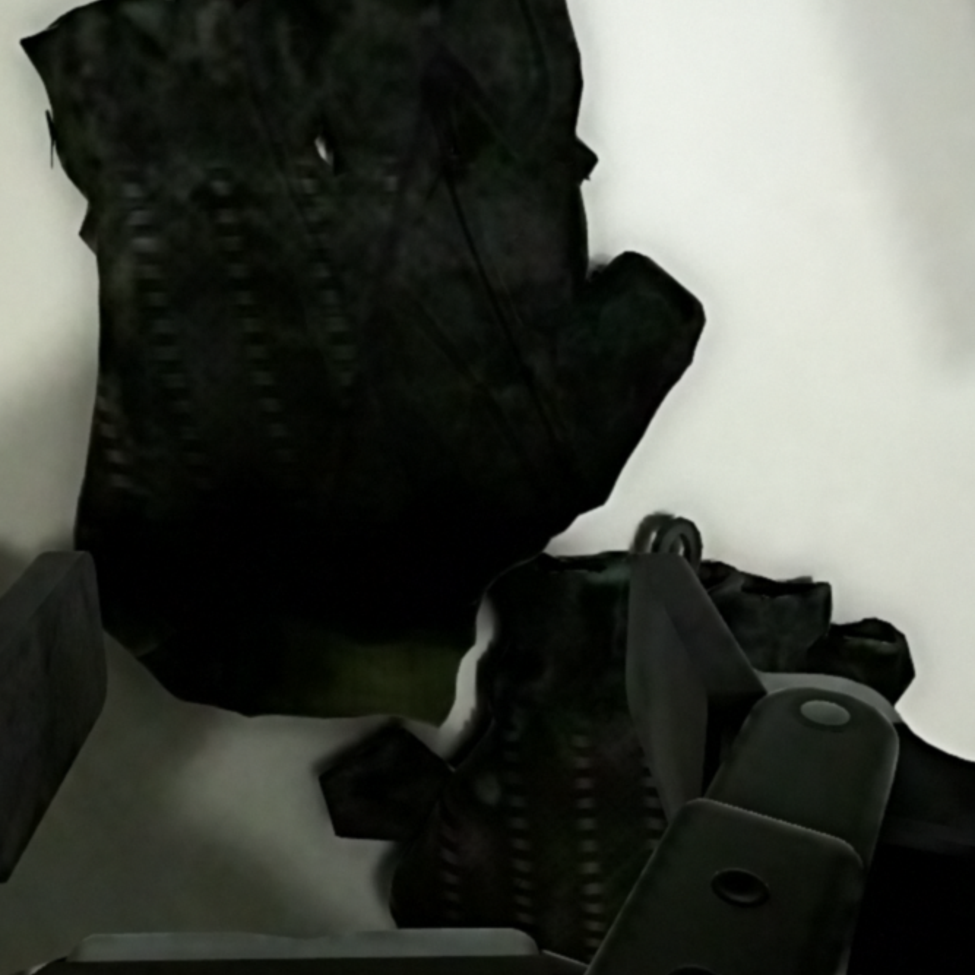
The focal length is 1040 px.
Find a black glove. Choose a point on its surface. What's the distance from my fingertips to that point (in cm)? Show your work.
Where the fingertips would meet: at (366, 604), depth ≈ 14.0 cm
Black glove: at (259, 401), depth ≈ 21.2 cm
Forward = object depth - fingertip depth = 21.2 - 14.0 = 7.2 cm
Right of the fingertips ≈ -2.6 cm
Down from the fingertips ≈ -3.6 cm
Straight-line distance = √(forward² + right² + down²) = √(7.2² + (-2.6)² + (-3.6)²) = 8.5 cm
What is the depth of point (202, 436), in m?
0.21
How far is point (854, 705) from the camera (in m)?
0.09
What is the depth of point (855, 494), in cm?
24.9
